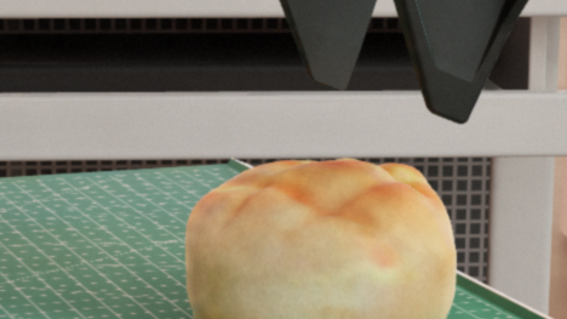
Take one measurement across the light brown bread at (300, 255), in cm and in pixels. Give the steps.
Real size ≈ 7.5 cm
Edges: (185, 260), (455, 249)
Apparent size = √((455 - 185)² + (260 - 249)²) = 270 px
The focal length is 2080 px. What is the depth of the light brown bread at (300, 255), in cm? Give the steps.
Distance from the camera = focal length × real size / apparent size = 2080 × 7.5 / 270 = 57.8 cm
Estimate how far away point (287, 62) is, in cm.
137.2
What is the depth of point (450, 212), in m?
1.667
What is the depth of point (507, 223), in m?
1.666
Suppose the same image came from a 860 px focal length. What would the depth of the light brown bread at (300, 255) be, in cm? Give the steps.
Distance from the camera = focal length × real size / apparent size = 860 × 7.5 / 270 = 23.9 cm
